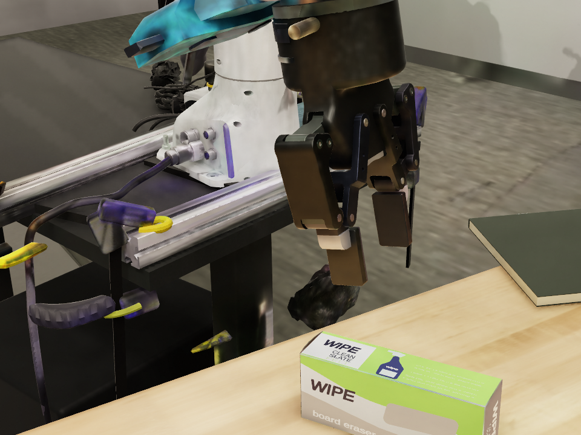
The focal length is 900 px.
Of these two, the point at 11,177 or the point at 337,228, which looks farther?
the point at 11,177

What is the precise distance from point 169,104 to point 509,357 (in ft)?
3.272

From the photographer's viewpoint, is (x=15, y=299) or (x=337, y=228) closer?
(x=337, y=228)

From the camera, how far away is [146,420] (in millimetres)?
632

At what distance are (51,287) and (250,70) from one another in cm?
83.1

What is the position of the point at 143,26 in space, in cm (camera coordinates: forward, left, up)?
(52.4, 8.6, 11.2)

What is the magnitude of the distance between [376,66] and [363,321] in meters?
0.297

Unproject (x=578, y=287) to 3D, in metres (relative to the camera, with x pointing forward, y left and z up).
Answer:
(0.776, -0.247, -0.060)

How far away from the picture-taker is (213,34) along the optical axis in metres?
0.538

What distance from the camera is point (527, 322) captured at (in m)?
0.747

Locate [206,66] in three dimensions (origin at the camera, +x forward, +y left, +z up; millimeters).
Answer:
(1513, 143, 256)

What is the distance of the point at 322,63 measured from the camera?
0.511m

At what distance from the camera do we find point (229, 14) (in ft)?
1.780

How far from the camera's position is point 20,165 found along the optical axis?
1.327m

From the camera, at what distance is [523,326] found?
74.1 centimetres

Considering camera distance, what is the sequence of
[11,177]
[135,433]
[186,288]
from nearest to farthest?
[135,433] < [11,177] < [186,288]

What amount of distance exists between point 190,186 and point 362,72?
28.78 inches

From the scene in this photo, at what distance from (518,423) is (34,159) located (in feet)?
3.072

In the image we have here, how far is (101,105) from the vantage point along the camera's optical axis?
1.606 metres

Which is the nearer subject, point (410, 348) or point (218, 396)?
point (218, 396)

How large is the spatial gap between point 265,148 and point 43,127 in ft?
1.585

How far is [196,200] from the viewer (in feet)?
3.613

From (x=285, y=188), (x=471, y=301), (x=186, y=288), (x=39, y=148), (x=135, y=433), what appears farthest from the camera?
(x=186, y=288)
